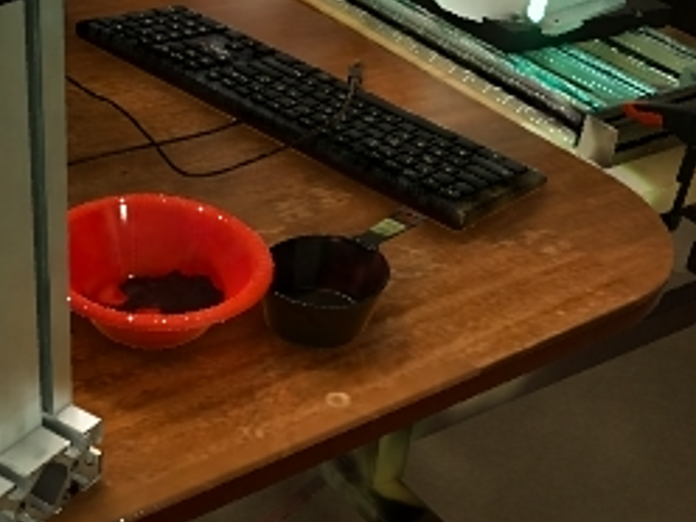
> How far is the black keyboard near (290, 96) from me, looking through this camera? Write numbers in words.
One hundred centimetres.
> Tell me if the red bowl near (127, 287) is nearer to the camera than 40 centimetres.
No.
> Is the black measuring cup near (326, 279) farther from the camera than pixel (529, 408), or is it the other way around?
Pixel (529, 408).
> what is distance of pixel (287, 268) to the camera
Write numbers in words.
Seventy-six centimetres.
